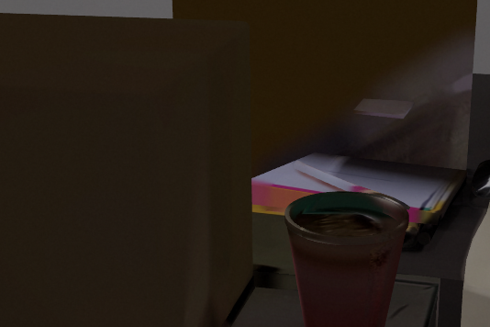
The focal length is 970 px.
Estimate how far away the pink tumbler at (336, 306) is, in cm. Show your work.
Actual size: about 5.8 cm
Opposite edges: (301, 306), (388, 308)
Size in the image = sqrt((388 - 301)^2 + (308 - 306)^2) = 87 px
Distance = focal length * actual size / size in the image = 970 * 5.8 / 87 = 64.7 cm
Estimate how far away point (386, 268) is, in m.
0.627
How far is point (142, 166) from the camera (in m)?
0.530
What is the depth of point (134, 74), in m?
0.555
